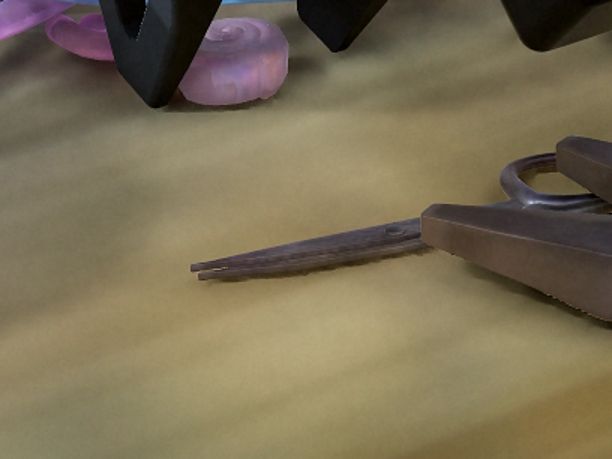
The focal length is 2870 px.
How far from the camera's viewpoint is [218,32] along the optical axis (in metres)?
0.560

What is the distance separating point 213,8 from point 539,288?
0.100 metres

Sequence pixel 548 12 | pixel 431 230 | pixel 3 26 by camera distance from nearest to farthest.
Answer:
pixel 548 12 → pixel 431 230 → pixel 3 26

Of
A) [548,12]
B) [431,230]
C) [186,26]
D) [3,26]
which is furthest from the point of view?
[3,26]

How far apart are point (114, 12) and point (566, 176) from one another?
0.104 meters

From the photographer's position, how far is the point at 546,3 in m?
0.444

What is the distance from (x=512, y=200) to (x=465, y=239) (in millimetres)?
36

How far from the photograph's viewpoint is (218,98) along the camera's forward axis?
1.827 ft

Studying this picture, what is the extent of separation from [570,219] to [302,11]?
13.8 cm

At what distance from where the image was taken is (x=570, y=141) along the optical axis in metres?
0.500

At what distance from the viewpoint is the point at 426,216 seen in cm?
47.3

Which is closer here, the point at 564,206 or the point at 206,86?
the point at 564,206

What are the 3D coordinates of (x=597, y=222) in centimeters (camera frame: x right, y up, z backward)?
(4.7, 0.1, -46.2)

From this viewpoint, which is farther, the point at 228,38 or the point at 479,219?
the point at 228,38

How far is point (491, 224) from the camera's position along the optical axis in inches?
18.36

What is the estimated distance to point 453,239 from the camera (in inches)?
18.52

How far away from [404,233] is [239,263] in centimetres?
2.9

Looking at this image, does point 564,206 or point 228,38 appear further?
point 228,38

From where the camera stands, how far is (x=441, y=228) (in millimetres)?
472

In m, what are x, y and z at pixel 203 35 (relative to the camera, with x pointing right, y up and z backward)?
(-0.019, 0.036, -0.538)

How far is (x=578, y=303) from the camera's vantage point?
458 millimetres

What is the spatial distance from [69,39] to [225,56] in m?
0.040

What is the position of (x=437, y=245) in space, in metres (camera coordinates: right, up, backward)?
(0.022, -0.003, -0.474)
